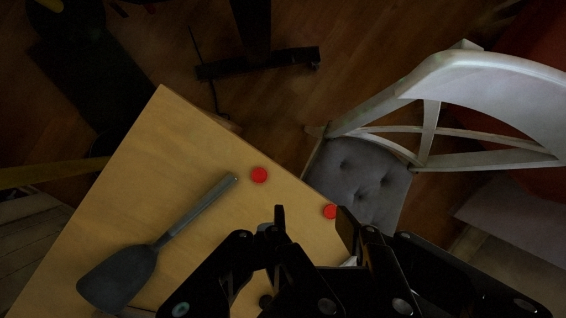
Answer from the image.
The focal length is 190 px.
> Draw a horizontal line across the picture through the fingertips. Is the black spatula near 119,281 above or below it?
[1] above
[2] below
2
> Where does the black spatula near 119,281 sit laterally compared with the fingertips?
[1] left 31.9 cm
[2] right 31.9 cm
1
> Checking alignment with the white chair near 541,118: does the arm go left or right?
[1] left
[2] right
2
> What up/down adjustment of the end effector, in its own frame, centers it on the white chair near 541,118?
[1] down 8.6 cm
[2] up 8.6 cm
2
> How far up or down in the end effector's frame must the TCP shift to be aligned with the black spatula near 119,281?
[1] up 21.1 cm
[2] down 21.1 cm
2
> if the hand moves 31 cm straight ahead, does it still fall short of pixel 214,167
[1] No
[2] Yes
1
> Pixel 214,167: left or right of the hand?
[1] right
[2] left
2
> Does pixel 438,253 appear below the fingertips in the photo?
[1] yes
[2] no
1
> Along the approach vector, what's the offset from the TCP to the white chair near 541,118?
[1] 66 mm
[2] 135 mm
2
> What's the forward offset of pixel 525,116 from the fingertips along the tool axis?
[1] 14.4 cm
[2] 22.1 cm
1
